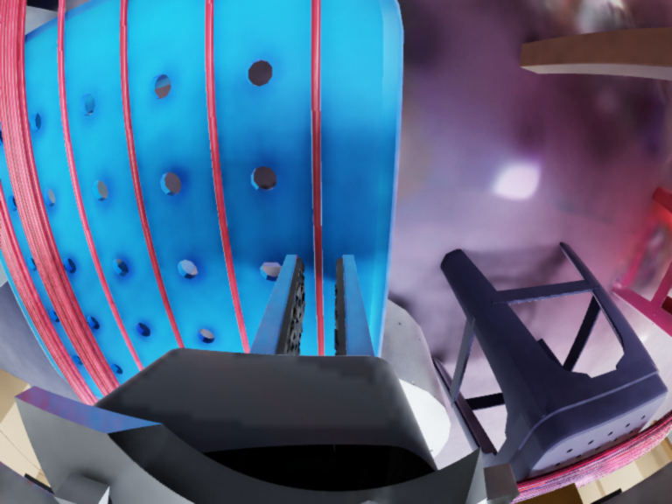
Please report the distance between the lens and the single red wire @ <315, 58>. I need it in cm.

about 9.9 centimeters

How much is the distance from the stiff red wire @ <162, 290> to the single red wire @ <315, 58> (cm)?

about 12.7 centimeters

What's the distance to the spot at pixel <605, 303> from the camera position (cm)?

about 45.4 centimeters

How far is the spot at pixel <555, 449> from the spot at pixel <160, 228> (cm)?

about 47.4 centimeters

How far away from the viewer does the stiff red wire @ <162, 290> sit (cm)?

about 14.4 centimeters

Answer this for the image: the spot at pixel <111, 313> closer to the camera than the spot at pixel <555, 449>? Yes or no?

yes

